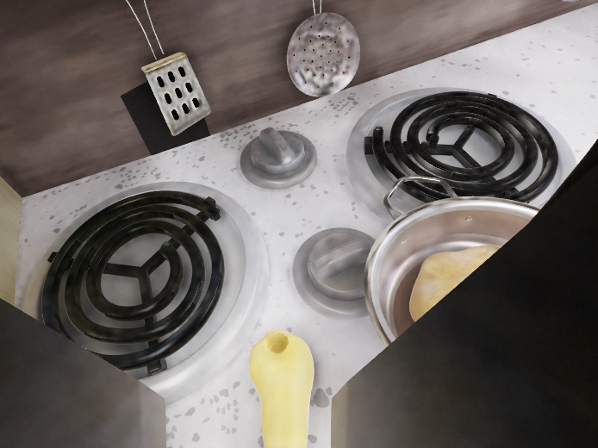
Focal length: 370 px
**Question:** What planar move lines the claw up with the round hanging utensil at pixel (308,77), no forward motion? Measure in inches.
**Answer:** 1.3 inches right and 4.4 inches up

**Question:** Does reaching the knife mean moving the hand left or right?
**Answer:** right

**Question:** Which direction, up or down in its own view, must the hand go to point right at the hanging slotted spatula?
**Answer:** up

